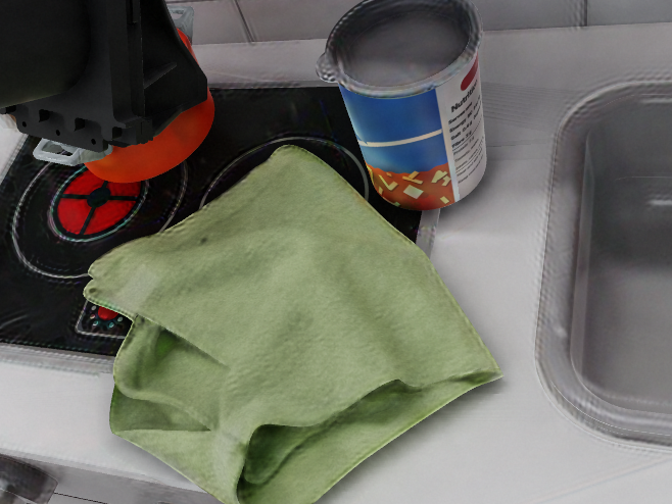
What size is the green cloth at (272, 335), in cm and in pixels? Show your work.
True size ≈ 15.5 cm
Endpoints: (123, 438), (411, 241)
Size in pixels = √((411 − 123)² + (438 − 241)²) = 349 px
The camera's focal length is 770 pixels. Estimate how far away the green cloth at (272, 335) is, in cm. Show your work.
Distance from the camera = focal length × true size / size in pixels = 770 × 15.5 / 349 = 34.2 cm
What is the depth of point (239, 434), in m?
0.302
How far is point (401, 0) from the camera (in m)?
0.336
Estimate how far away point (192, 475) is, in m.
0.319
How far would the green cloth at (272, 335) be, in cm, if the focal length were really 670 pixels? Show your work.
Distance from the camera = focal length × true size / size in pixels = 670 × 15.5 / 349 = 29.8 cm
